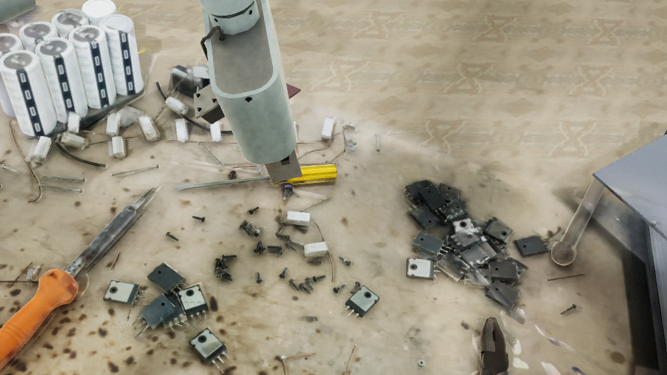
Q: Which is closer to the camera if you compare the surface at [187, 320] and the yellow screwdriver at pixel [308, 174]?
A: The surface at [187, 320].
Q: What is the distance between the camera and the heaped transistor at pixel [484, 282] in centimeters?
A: 63.7 centimeters.
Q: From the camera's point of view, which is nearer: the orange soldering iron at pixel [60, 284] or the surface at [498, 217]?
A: The orange soldering iron at pixel [60, 284].
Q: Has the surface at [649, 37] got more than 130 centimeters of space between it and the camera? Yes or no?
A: No.
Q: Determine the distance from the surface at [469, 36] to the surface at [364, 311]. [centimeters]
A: 46.7 centimeters.
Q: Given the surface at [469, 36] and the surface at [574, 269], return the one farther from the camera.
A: The surface at [469, 36].
